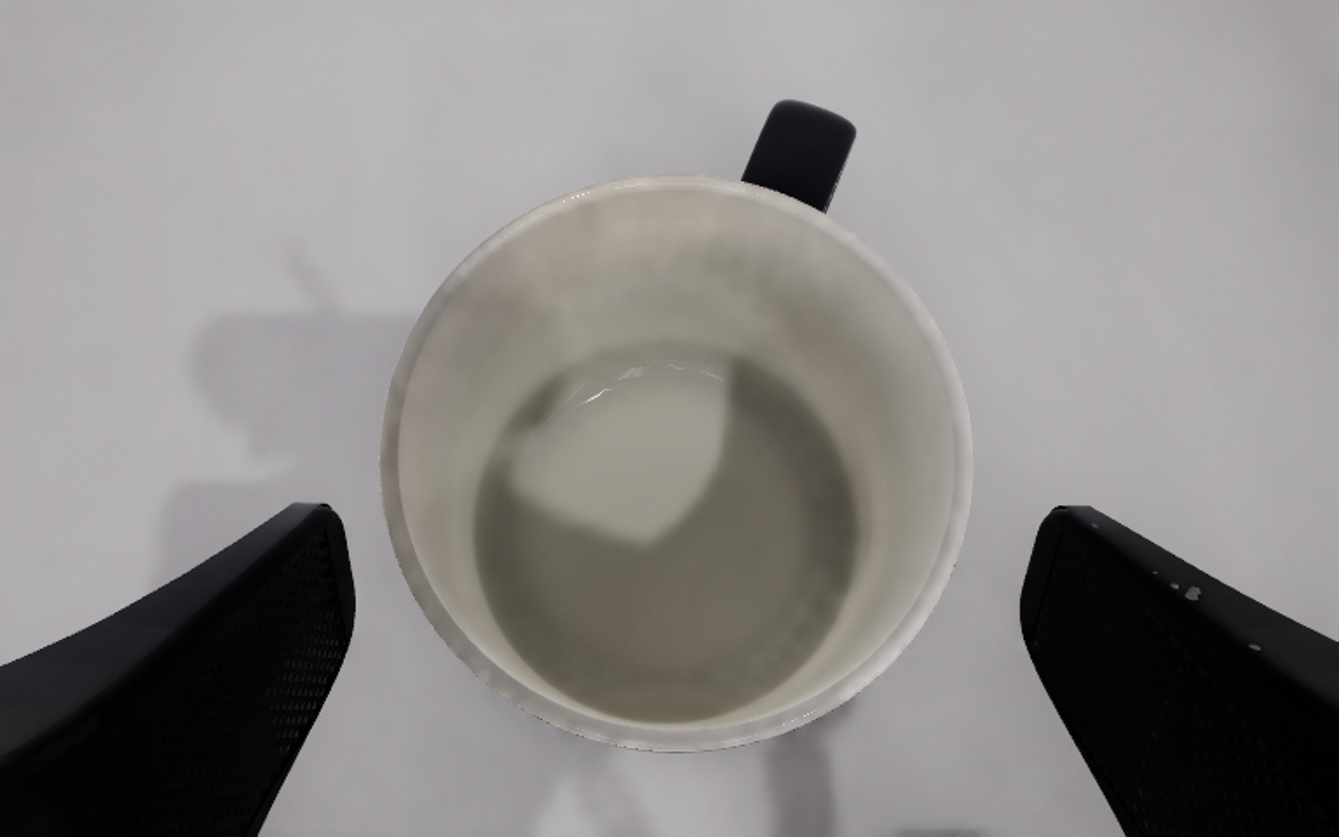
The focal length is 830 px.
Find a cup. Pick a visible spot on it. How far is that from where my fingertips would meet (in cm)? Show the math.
Where the fingertips would meet: pixel (689, 553), depth ≈ 12.1 cm
Cup: pixel (591, 452), depth ≈ 19.9 cm
Ahead = object depth − fingertip depth = 19.9 − 12.1 = 7.8 cm
Right of the fingertips ≈ -2.2 cm
Down from the fingertips ≈ -1.1 cm
Straight-line distance = √(ahead² + right² + down²) = √(7.8² + (-2.2)² + (-1.1)²) = 8.2 cm
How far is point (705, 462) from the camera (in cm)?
19.9
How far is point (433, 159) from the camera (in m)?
0.226
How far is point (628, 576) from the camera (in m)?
0.191
